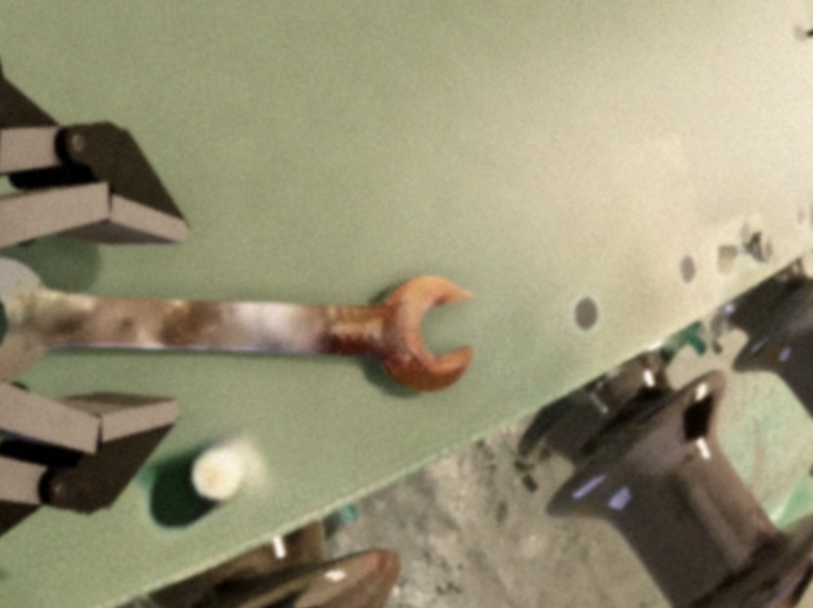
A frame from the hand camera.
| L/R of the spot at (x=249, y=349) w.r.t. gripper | right |
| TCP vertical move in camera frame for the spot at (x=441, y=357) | down |
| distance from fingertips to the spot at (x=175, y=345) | 1.6 cm |
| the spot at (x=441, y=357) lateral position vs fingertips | 8.0 cm right |
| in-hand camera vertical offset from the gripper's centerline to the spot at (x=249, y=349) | 0.9 cm down |
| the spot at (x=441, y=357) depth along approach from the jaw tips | 6.9 cm |
